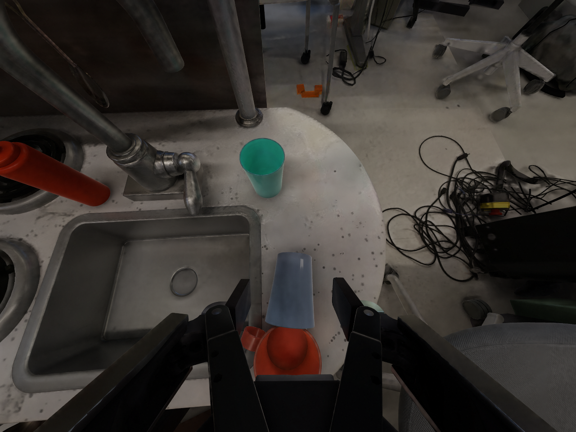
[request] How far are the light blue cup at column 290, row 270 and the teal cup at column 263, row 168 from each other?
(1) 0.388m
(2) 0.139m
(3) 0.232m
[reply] 2
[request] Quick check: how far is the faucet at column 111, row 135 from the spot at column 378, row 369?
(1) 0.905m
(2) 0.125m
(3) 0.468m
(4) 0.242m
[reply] 4
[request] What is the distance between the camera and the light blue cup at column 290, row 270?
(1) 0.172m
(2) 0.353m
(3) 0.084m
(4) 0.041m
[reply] 1
